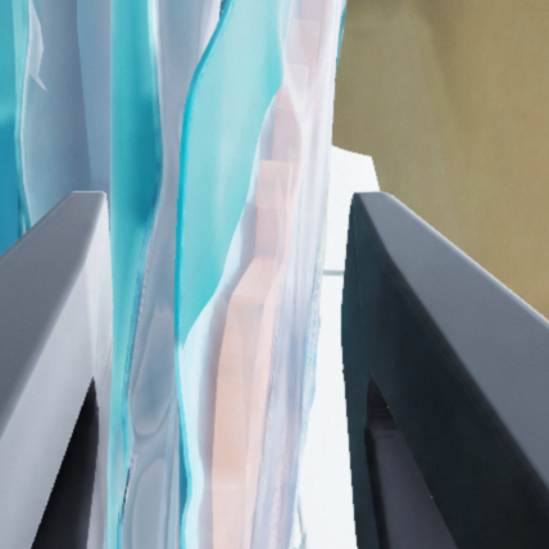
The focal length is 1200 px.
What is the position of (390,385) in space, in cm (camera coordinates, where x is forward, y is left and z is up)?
(7.6, -0.7, -0.7)

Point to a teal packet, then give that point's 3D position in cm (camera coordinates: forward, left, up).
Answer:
[257,49], at (13.6, 0.2, 2.6)

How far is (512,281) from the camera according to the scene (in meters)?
0.36

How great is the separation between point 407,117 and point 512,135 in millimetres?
30

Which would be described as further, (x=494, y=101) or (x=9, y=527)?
(x=494, y=101)

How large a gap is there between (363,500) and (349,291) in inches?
0.63

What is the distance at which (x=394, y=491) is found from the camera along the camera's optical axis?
0.277 feet

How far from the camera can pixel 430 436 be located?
6.6 cm

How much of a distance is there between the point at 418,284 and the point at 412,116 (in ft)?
0.92

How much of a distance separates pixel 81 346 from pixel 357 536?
1.14 inches

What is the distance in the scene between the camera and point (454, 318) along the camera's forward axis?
6.6cm

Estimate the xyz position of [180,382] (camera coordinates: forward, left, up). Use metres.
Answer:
(0.117, 0.009, -0.010)

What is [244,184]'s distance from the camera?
0.13 metres

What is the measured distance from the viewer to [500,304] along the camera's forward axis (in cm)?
6.8

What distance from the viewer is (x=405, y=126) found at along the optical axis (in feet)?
1.14

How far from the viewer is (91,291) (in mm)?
79

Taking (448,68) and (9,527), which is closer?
(9,527)
